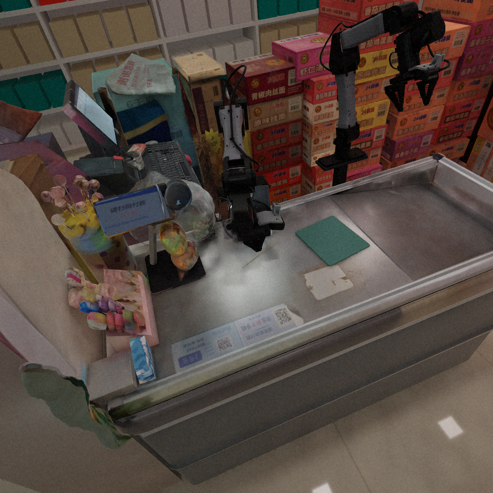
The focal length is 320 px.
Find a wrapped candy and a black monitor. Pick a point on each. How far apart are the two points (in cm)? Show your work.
Wrapped candy: pixel (98, 323), depth ≈ 70.9 cm
Black monitor: pixel (106, 132), depth ≈ 107.2 cm
Gap in the image plane ≈ 57.4 cm
Depth gap = 107.2 - 70.9 = 36.3 cm
Total distance = sqrt(gap in the image plane^2 + depth gap^2) = sqrt(57.4^2 + 36.3^2) = 67.9 cm
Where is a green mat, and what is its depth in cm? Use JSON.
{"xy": [323, 243], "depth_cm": 101.2}
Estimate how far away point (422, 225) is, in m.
1.097
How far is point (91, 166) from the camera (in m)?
1.008
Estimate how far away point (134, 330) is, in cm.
77.0
